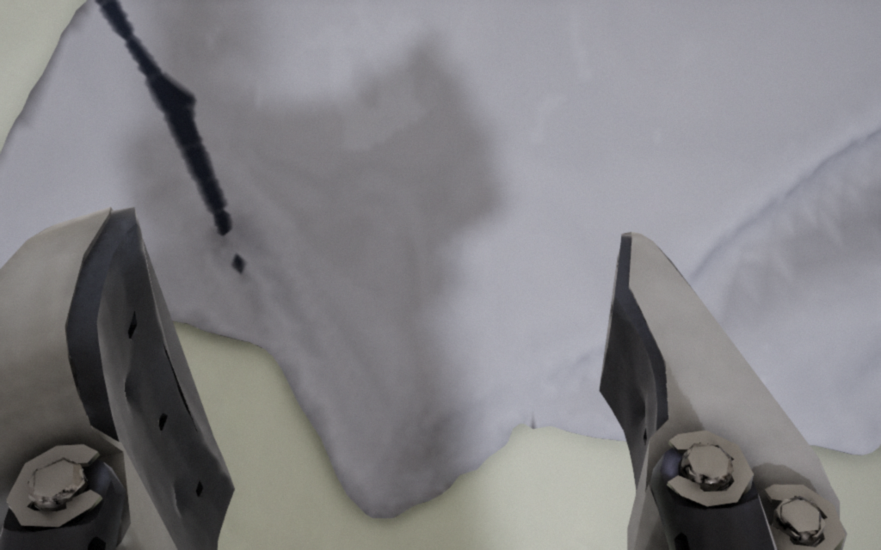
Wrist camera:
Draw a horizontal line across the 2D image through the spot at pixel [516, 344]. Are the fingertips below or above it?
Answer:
In the 2D image, the fingertips are above the spot at pixel [516, 344].
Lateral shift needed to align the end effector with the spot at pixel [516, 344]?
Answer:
Best guess: 1.4 inches to the right.
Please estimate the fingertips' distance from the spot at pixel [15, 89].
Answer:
Around 9.4 inches, I'd say.
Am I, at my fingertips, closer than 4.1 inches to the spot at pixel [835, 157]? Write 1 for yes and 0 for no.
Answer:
0
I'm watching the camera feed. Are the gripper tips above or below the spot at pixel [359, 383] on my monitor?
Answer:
The gripper tips appear above the spot at pixel [359, 383] in the photo.
